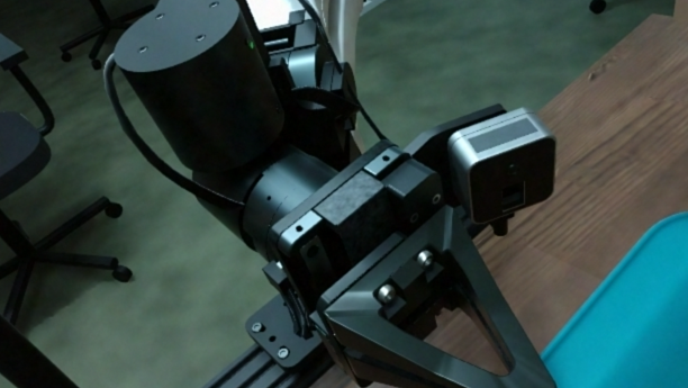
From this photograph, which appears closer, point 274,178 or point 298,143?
point 274,178

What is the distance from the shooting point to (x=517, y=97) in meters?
1.981

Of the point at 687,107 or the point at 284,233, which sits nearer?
the point at 284,233

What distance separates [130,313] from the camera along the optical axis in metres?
1.665

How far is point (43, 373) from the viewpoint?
37.4cm

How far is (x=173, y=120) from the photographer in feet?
0.802

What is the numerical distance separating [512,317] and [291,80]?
0.560 feet

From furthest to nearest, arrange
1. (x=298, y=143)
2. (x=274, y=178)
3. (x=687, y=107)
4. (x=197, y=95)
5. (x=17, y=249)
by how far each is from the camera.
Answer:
(x=17, y=249) > (x=687, y=107) > (x=298, y=143) > (x=274, y=178) > (x=197, y=95)

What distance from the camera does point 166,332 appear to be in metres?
1.572

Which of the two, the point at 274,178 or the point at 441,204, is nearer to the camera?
the point at 441,204

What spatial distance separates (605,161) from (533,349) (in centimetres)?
43.9

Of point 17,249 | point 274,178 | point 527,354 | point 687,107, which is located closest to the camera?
point 527,354

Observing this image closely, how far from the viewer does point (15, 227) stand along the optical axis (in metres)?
1.742

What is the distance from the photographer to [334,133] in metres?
0.328

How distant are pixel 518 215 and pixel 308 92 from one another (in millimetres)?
337

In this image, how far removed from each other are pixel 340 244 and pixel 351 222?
0.027 metres

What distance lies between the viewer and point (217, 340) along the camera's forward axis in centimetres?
150.4

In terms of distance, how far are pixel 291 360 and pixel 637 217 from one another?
333 mm

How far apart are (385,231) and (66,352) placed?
1657 millimetres

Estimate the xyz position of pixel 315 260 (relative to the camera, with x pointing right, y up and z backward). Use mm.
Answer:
(-11, -26, -221)

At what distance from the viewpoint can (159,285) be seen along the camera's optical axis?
5.663ft

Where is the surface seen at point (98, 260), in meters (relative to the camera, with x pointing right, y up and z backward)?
(-0.746, -0.201, -1.730)

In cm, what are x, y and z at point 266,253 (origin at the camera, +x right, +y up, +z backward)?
(-3.6, -2.8, -26.8)
